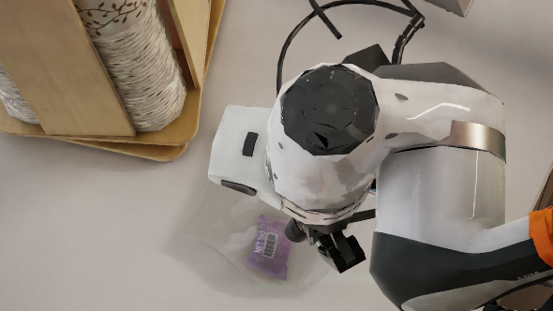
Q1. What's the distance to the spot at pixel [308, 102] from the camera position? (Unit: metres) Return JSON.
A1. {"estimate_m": 1.17}

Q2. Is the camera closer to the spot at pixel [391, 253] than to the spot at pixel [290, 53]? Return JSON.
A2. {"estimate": true}

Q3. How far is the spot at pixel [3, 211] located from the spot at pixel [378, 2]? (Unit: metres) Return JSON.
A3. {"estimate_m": 0.54}

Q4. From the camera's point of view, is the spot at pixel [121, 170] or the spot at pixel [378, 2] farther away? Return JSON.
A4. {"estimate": "spot at pixel [121, 170]"}

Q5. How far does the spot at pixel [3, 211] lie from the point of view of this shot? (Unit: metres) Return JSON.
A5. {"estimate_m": 1.75}

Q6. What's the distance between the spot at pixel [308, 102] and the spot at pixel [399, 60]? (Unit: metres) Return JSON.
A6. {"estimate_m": 0.20}

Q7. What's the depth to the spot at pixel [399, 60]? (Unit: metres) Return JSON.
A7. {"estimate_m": 1.35}

